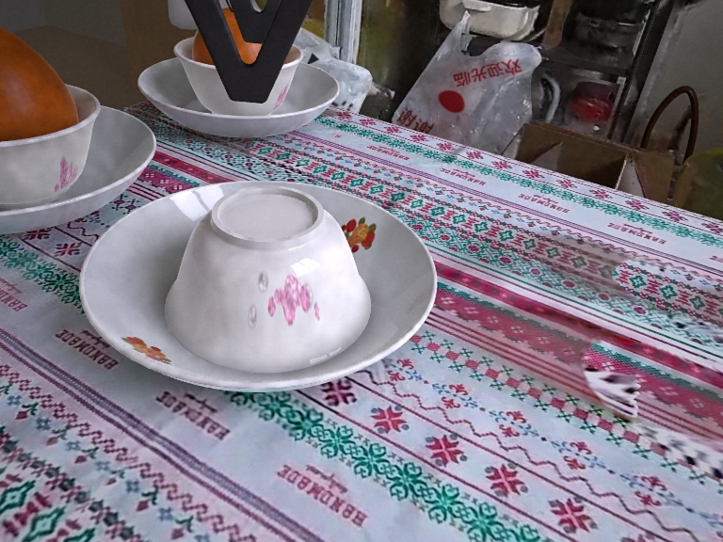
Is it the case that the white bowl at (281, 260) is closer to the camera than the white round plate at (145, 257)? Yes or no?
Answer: Yes.
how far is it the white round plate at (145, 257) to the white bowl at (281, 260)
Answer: Around 100 millimeters.
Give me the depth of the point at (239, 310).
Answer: Around 267 millimeters.
